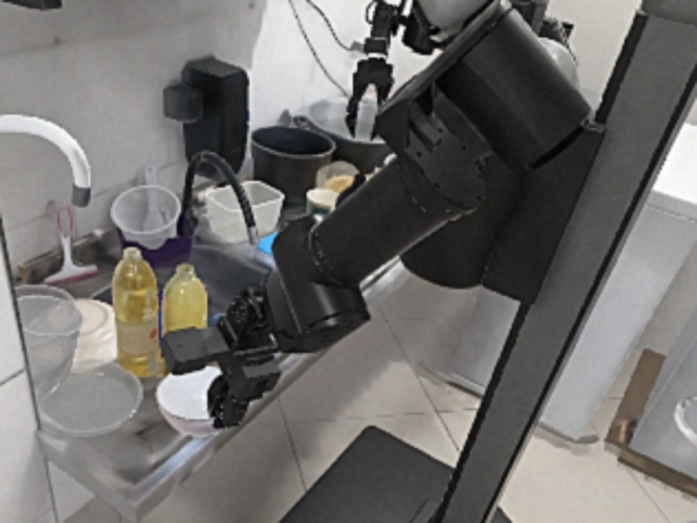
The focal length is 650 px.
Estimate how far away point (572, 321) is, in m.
0.986
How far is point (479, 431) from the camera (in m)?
1.192
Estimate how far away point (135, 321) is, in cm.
106.4
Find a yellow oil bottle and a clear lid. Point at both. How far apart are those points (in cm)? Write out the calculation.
Yellow oil bottle: pixel (140, 296), depth ≈ 103.9 cm
Clear lid: pixel (82, 411), depth ≈ 108.1 cm
Offset in the image plane ≈ 21.5 cm
Depth offset = 108.1 - 103.9 = 4.2 cm
Total distance = sqrt(offset in the image plane^2 + depth offset^2) = sqrt(21.5^2 + 4.2^2) = 21.9 cm
